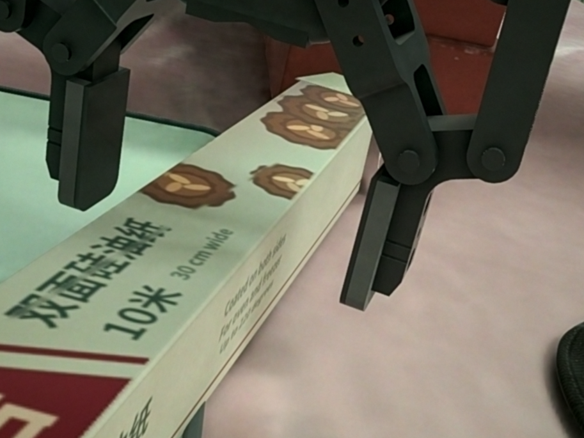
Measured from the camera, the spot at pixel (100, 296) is 0.187 m away.
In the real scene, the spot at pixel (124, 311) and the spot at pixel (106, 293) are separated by 0.008 m, point to point.
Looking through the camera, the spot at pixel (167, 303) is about 0.191 m away.
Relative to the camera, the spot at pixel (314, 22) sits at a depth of 0.202 m.
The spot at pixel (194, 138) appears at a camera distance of 0.385 m.
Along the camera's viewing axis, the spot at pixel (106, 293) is 0.189 m out.
